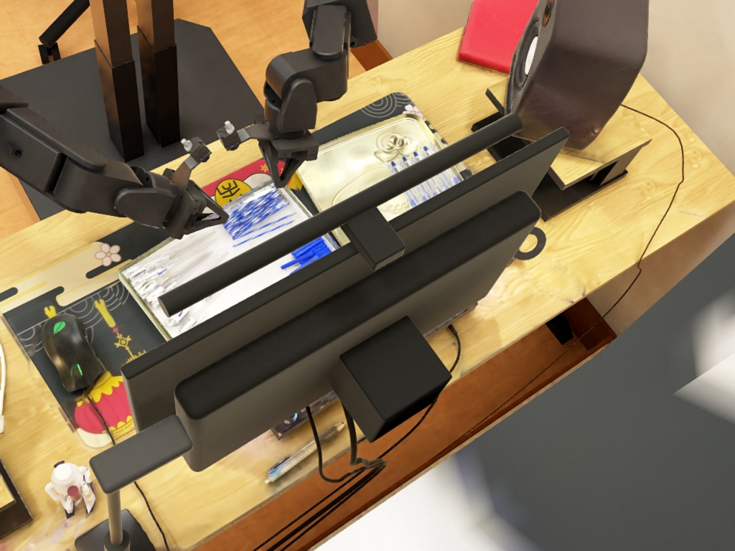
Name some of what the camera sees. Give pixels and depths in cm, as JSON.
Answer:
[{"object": "black mouse", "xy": [73, 362], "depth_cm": 126.6}, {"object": "clear barrel", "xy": [167, 266], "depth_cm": 136.2}]

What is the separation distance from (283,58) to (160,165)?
36.71 inches

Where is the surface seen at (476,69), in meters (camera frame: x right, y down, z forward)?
(0.208, -0.390, 1.675)

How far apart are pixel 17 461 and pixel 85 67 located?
1.251 metres

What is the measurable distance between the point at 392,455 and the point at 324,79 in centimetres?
115.6

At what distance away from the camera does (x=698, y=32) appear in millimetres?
1591

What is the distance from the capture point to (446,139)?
5.225ft

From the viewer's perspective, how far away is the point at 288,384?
98.7 cm

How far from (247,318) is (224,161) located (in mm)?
687

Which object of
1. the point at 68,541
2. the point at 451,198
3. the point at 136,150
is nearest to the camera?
the point at 451,198

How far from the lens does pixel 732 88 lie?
62.48 inches

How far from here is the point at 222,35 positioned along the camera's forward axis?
2.617 meters

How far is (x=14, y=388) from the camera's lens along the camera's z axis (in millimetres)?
1273

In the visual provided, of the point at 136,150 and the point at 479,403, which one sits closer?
the point at 136,150

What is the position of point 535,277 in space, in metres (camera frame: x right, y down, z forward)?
(0.285, 0.003, 1.498)

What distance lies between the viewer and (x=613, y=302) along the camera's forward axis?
86.02 inches

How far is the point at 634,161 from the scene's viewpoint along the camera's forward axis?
1642 mm

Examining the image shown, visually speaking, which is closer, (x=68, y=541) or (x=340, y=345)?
(x=340, y=345)
